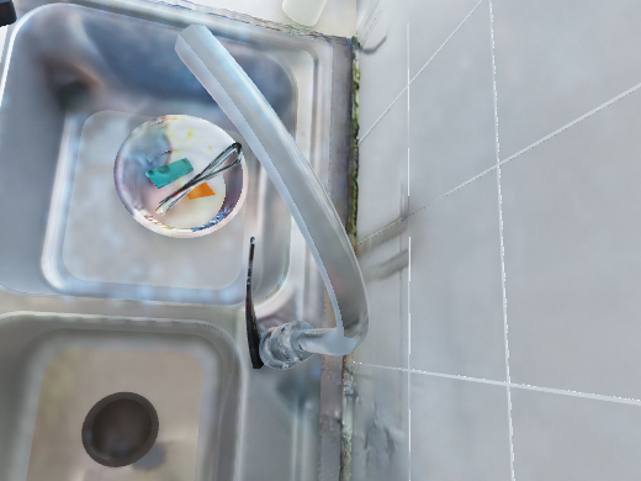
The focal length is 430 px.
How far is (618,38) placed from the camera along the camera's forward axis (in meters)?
0.233

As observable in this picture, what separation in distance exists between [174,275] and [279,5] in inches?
17.03

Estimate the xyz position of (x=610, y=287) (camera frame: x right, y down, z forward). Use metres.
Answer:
(0.146, 0.024, 0.219)

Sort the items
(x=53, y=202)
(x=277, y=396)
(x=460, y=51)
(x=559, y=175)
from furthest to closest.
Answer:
(x=53, y=202)
(x=277, y=396)
(x=460, y=51)
(x=559, y=175)

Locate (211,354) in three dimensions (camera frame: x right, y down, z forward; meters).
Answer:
(-0.166, 0.174, 0.645)

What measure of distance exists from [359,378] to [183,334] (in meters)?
0.278

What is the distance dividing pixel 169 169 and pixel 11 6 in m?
0.367

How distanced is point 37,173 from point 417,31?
529mm

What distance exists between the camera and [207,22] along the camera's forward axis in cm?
58.6

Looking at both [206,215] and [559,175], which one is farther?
[206,215]

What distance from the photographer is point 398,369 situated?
42.0 cm

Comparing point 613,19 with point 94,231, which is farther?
point 94,231

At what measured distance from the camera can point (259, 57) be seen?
0.624m

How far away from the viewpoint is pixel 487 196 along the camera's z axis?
32.1 centimetres

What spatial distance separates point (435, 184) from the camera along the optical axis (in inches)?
15.47

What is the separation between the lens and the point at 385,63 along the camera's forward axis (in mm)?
541

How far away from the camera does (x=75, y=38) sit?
23.26 inches

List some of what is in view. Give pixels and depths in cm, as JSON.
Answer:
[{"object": "metal tap", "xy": [229, 88], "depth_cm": 19.6}, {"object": "dark tap lever", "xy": [257, 361], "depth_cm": 48.9}]
